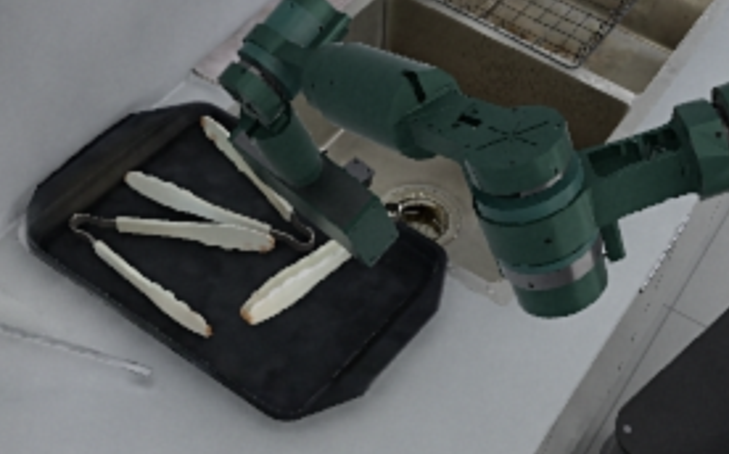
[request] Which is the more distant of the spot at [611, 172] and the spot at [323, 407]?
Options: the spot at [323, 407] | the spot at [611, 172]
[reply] the spot at [323, 407]
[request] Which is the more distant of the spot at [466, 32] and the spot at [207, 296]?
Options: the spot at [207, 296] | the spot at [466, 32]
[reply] the spot at [466, 32]
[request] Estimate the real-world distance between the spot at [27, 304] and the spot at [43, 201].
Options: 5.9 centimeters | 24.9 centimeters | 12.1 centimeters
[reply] 12.1 centimeters
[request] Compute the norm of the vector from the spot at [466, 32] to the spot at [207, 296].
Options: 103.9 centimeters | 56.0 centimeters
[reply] 56.0 centimeters
